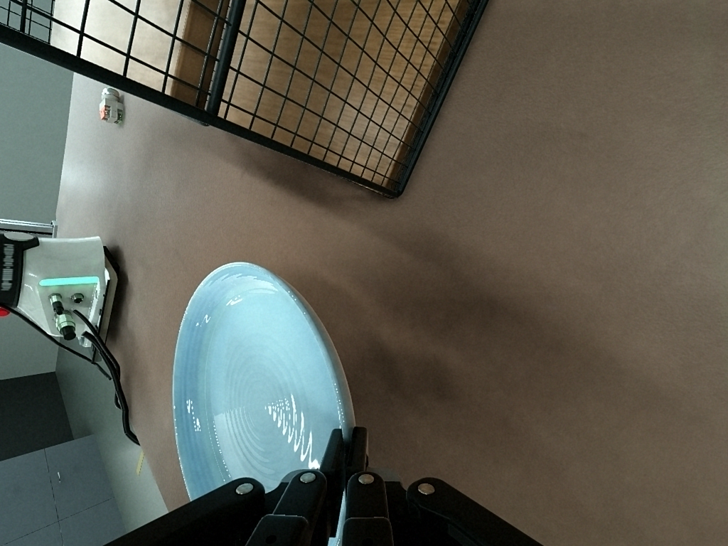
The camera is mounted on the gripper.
What's the spatial distance between the point at (675, 457) and the black wire shelf located at (367, 104)? No need to be exact. Spell it out.
=> twenty-seven centimetres
what depth is the black wire shelf located at (367, 104) at
No need to be exact. Spell it out.
=> twenty-four centimetres
How much is the distance from the point at (141, 354) to the point at (322, 30)? No need to be exact. Spell it out.
=> fifty-seven centimetres
